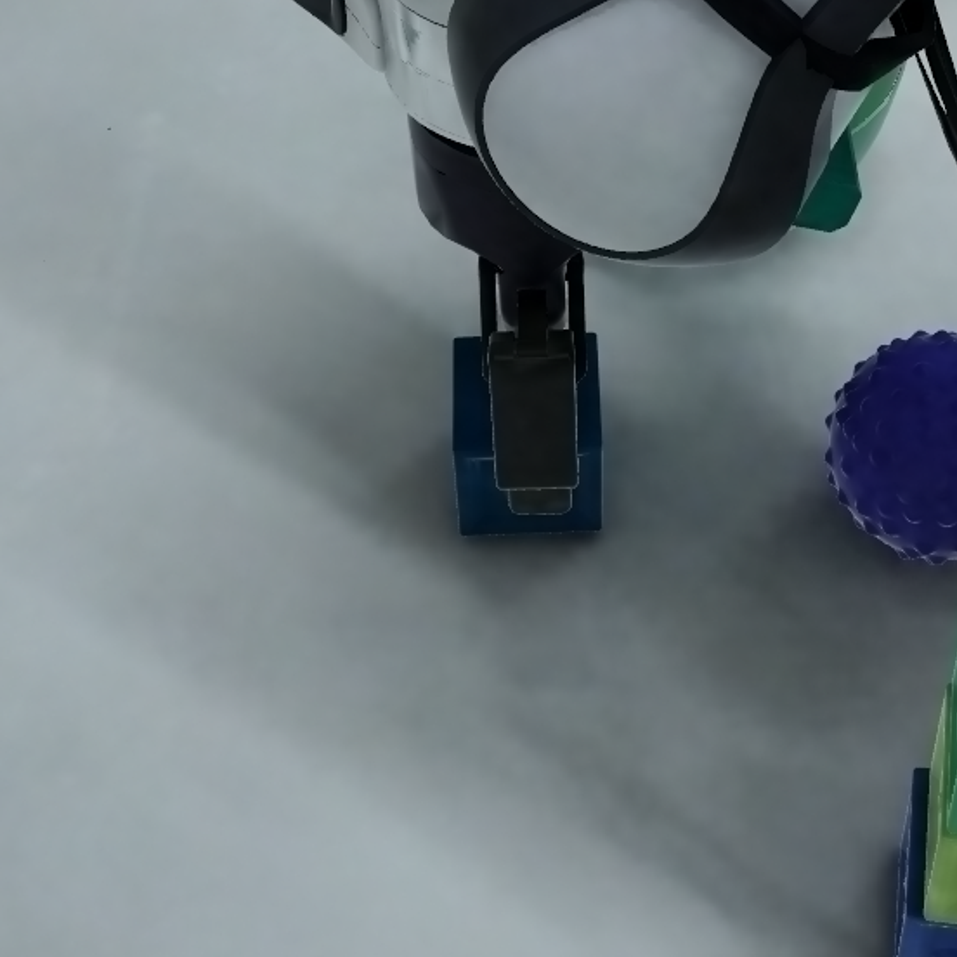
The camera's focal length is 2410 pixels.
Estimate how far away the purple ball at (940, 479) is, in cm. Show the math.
Real span ≈ 8.4 cm
Opposite edges: (937, 564), (947, 332)
Span in pixels = √((947 - 937)² + (564 - 332)²) = 232 px
Depth = focal length × real span / span in pixels = 2410 × 8.4 / 232 = 87.3 cm
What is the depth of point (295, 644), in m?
0.88
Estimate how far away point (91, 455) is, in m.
0.94
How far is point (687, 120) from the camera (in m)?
0.56
